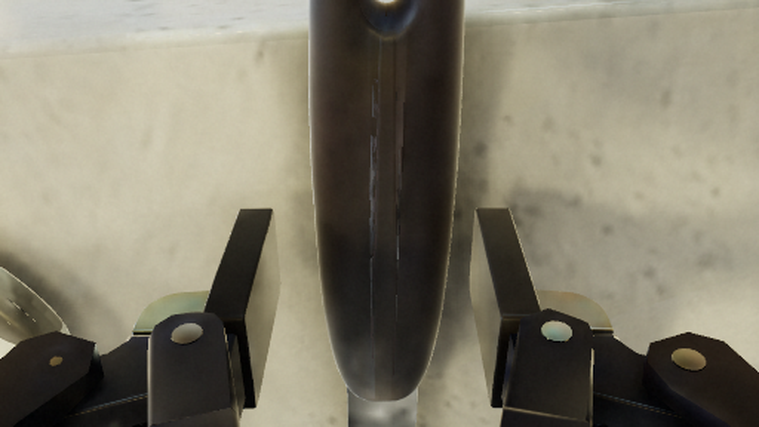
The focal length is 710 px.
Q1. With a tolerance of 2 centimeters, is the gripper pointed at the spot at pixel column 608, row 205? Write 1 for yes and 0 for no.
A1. 0

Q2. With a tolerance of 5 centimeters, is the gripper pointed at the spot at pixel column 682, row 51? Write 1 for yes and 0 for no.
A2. 0

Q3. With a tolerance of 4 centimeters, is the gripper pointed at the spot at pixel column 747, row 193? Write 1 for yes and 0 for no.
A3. 0

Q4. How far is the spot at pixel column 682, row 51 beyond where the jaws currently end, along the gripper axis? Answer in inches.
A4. 0.4 inches

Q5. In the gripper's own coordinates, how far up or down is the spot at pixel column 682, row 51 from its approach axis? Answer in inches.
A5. 1.6 inches up

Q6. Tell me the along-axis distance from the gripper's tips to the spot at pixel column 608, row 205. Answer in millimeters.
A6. 12 millimeters

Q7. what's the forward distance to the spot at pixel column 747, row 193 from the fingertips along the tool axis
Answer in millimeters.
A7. 13 millimeters

